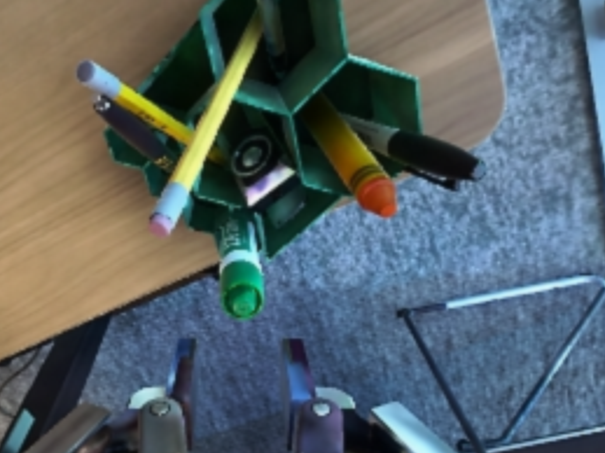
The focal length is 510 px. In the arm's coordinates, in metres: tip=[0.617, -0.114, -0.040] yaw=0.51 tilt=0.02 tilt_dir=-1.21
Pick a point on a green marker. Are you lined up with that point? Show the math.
Green marker: pixel (234, 232)
Where the gripper would land: (238, 318)
Error right in the image ≈ -0.002 m
Error up in the image ≈ 0.015 m
Image right, in the arm's axes = (cos(yaw), sin(yaw)) = (cos(0.51), sin(0.51)) = (0.873, 0.488)
Image up, in the arm's axes = (-sin(yaw), cos(yaw)) = (-0.488, 0.873)
Move = error right × image right + error up × image up = -0.002 × (0.873, 0.488) + 0.015 × (-0.488, 0.873) = (-0.009, 0.012) m
Target = tip + move = (0.617, -0.114) + (-0.009, 0.012) = (0.608, -0.102) m
Length of the move = √((-0.009)² + 0.012²) = 0.015 m
Lined up (within 0.02 m)? 0.015 < 0.02, so yes
